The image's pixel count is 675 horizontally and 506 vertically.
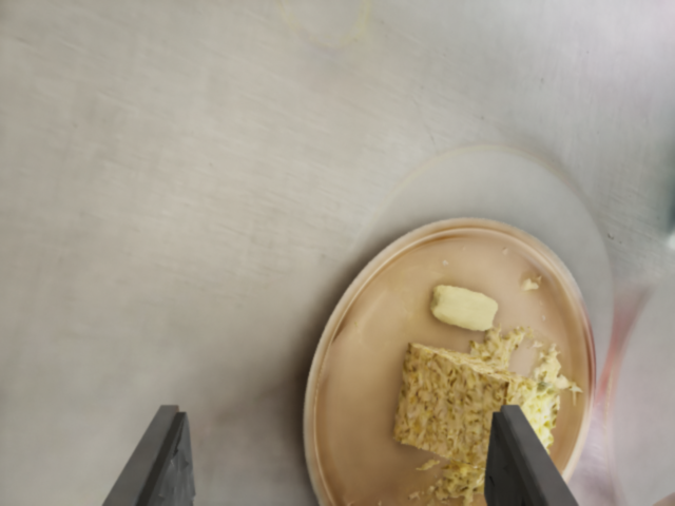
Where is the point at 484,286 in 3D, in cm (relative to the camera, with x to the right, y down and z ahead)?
(12.3, 2.8, 48.0)

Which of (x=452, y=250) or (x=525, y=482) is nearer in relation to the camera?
(x=525, y=482)

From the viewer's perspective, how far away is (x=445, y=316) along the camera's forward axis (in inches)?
17.65

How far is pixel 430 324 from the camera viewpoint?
1.496ft

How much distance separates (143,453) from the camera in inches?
4.47

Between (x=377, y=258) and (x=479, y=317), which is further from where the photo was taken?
(x=479, y=317)

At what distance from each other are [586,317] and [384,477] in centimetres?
22.9

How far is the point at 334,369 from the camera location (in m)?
0.418

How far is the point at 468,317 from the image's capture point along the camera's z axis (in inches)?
17.92

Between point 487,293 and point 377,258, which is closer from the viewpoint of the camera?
point 377,258

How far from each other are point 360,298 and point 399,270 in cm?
4.1

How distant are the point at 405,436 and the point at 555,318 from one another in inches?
7.32

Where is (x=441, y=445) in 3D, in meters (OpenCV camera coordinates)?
(0.071, 0.132, 0.396)

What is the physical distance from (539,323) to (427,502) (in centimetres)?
18.0

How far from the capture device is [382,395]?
436 millimetres

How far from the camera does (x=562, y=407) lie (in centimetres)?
51.9

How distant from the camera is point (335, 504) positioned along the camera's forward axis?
40.9 centimetres
